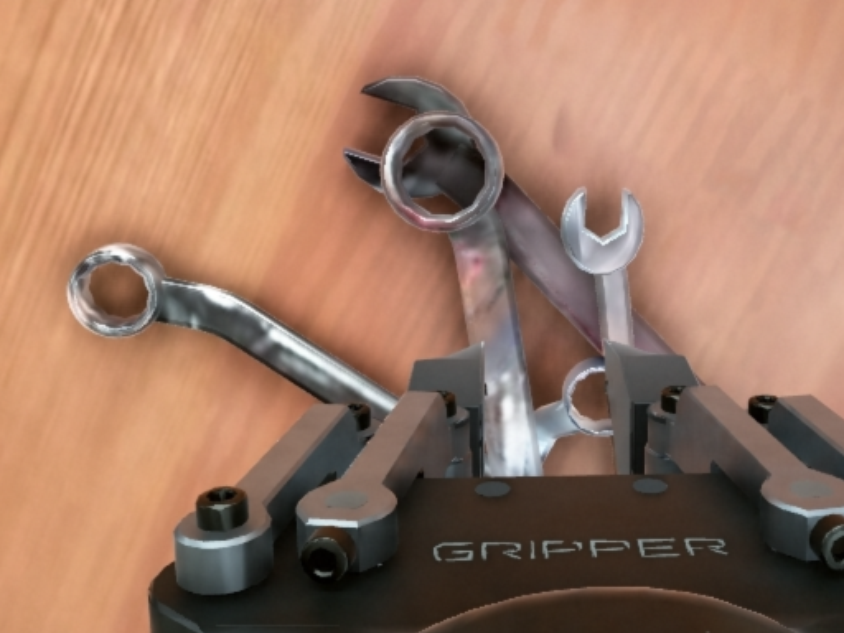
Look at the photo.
* **jaw tip to the combination spanner seen at (511, 455) distance (millimeters):** 47
* **Up or down in image to aim the jaws at the thin spanner seen at (590, 248):** up
* **point (231, 22) horizontal side vs hand:** left
